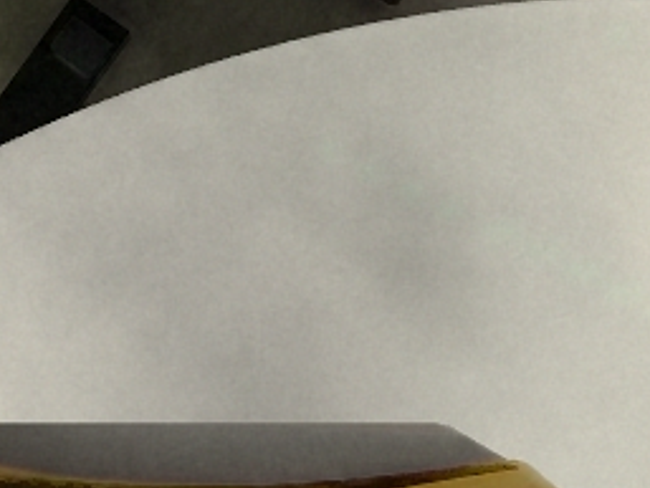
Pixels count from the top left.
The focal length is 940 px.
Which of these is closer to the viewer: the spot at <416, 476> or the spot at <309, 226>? the spot at <416, 476>
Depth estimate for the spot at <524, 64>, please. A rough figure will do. 29 cm
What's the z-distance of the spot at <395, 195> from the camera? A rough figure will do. 28 cm
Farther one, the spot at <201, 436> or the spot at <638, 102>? the spot at <638, 102>
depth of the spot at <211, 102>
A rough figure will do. 28 cm
